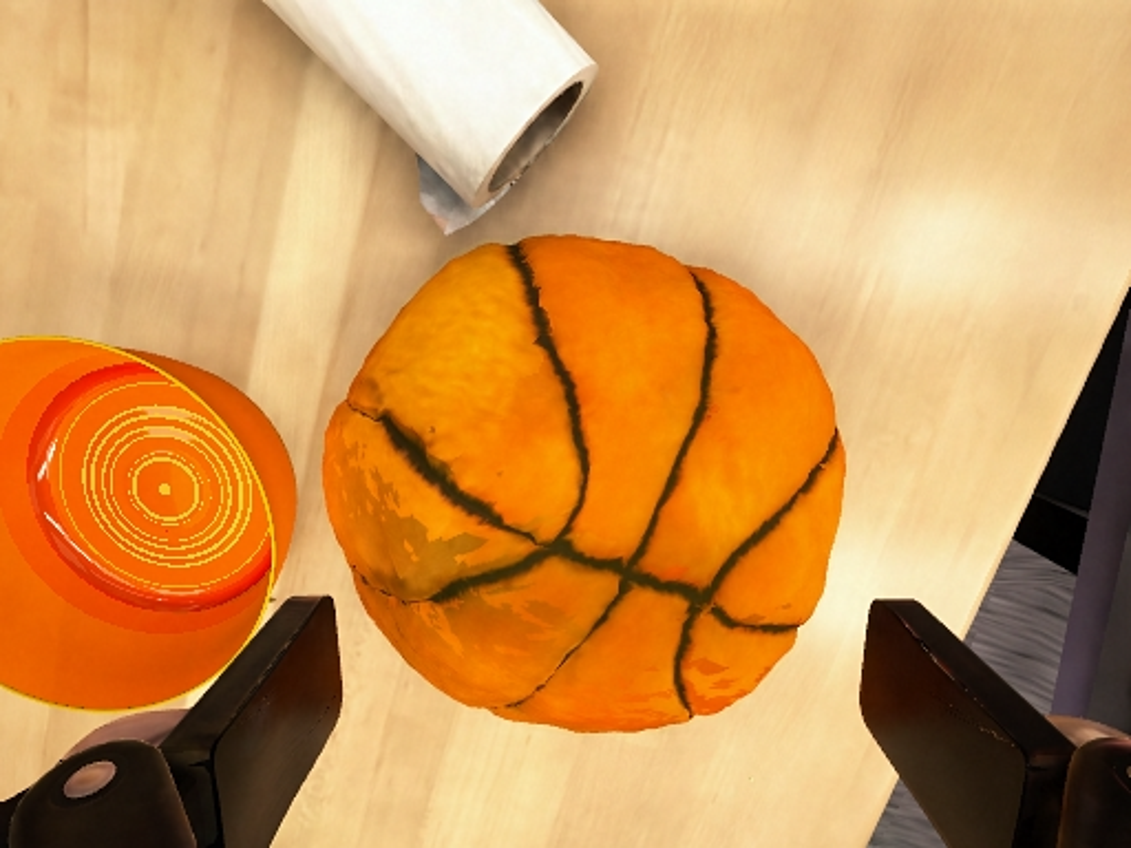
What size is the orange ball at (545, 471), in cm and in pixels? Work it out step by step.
Real size ≈ 12.6 cm
Endpoints: (335, 401), (834, 568)
Apparent size = √((834 − 335)² + (568 − 401)²) = 526 px
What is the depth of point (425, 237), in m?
0.23
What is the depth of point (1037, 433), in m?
0.24
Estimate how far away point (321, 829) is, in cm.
27.7
